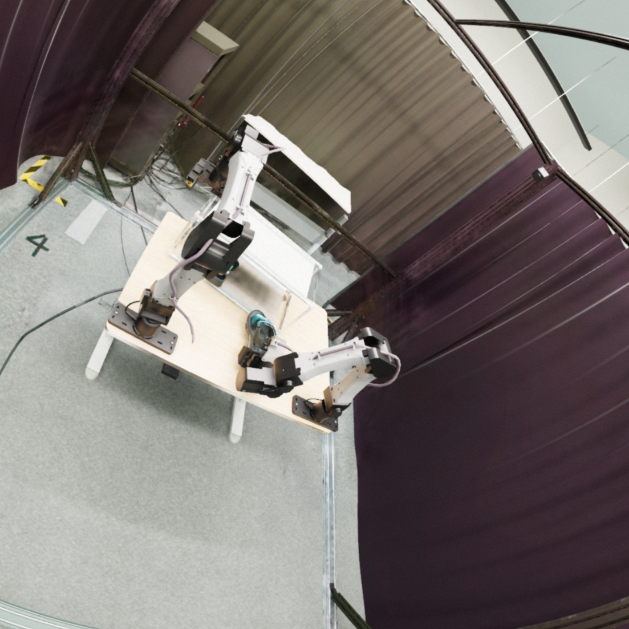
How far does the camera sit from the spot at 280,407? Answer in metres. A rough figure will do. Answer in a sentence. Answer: The distance from the camera to the spot at 280,407 is 1.1 metres.
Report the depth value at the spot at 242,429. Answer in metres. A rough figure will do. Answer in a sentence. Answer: Looking through the camera, the spot at 242,429 is about 1.7 metres away.
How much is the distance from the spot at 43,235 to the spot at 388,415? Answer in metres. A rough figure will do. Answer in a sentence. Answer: The spot at 388,415 lies at a distance from the spot at 43,235 of about 2.2 metres.
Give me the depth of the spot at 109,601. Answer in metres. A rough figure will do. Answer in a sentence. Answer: Looking through the camera, the spot at 109,601 is about 0.9 metres away.
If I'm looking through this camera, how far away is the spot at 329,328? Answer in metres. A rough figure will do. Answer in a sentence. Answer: The range from the camera to the spot at 329,328 is 2.7 metres.
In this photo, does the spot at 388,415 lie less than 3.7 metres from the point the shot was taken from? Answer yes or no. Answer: yes
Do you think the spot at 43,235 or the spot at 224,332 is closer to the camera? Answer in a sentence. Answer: Of the spot at 43,235 and the spot at 224,332, the lower depth value goes to the spot at 224,332.
